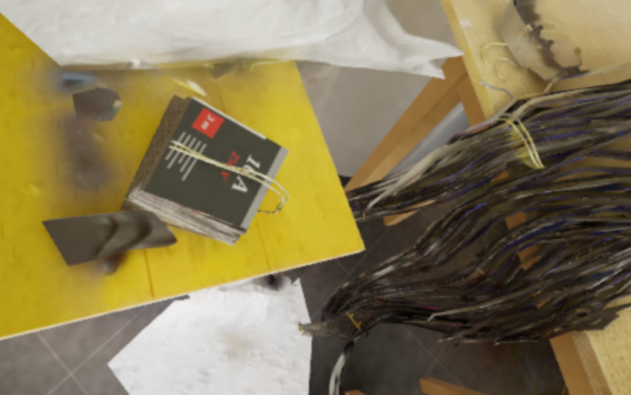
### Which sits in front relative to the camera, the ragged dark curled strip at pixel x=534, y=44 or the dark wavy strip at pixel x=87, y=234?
dark wavy strip

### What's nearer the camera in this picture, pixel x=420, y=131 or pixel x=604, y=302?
pixel x=604, y=302

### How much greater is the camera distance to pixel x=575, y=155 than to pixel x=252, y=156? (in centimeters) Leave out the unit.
7.5

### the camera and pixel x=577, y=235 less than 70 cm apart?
yes

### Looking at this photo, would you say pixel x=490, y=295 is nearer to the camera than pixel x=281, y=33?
yes

